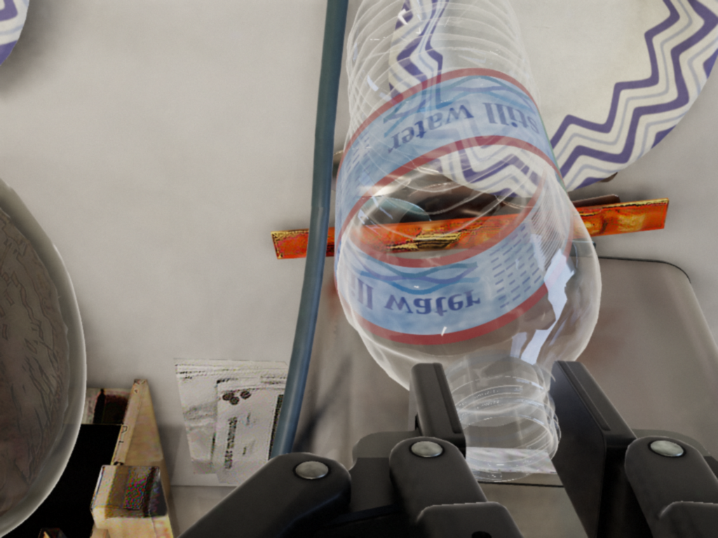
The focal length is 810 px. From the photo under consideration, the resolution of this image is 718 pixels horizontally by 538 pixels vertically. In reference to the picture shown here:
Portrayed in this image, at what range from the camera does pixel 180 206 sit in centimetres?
46.4

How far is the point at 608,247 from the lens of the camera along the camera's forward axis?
0.483m

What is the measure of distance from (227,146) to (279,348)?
0.159m

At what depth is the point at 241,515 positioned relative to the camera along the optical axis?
11.0 centimetres

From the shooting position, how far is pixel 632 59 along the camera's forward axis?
39.6cm

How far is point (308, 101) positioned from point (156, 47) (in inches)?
3.14

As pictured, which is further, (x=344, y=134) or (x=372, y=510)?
(x=344, y=134)

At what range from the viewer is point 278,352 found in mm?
543

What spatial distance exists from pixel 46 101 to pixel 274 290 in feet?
0.564

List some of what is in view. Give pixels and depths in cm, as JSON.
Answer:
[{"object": "orange packet", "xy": [629, 214], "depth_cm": 43.3}, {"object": "wooden block", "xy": [141, 504], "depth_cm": 46.1}]

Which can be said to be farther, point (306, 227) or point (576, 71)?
point (306, 227)

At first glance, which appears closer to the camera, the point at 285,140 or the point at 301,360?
the point at 301,360

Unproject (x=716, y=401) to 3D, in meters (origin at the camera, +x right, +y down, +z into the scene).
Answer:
(0.179, 0.066, 0.405)

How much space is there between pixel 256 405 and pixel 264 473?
18.28 inches

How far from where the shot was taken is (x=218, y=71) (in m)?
0.409

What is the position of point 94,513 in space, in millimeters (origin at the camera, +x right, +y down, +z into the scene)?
(-151, 139, 461)

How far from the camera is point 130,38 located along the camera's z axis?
397 mm

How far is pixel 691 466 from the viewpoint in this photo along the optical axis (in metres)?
0.122
